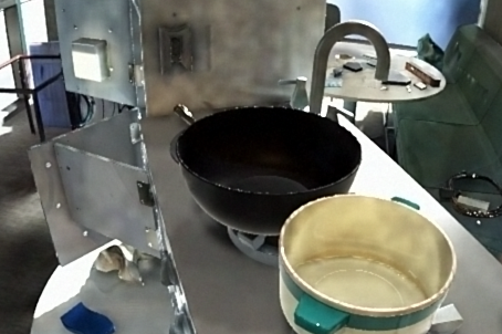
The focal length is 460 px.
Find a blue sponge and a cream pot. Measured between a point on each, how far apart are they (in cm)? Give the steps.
Blue sponge: at (100, 324), depth ≈ 85.9 cm
Cream pot: at (340, 280), depth ≈ 36.3 cm
Difference in the image plane ≈ 46.5 cm
Depth difference = 85.9 − 36.3 = 49.6 cm
Straight-line distance = √(difference in the image plane² + depth difference²) = √(46.5² + 49.6²) = 68.0 cm
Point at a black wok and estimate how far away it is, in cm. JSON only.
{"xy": [231, 184], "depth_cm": 47.0}
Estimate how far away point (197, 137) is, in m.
0.45
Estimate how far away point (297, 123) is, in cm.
48.7
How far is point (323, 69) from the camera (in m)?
0.59
